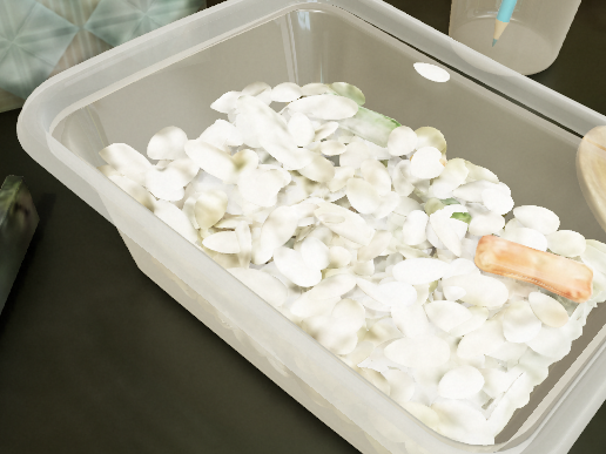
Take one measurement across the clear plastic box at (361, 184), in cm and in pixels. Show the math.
Actual size: about 13.2 cm
Edges: (241, 354), (462, 44)
Apparent size = sqrt((462 - 241)^2 + (354 - 44)^2) = 381 px
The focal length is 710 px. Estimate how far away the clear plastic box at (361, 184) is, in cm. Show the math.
Distance from the camera = focal length * actual size / apparent size = 710 * 13.2 / 381 = 24.6 cm
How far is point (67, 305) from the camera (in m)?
0.24
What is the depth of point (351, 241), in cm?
23.2
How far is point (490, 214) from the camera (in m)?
0.24
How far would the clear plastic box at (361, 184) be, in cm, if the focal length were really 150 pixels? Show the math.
Distance from the camera = focal length * actual size / apparent size = 150 * 13.2 / 381 = 5.2 cm
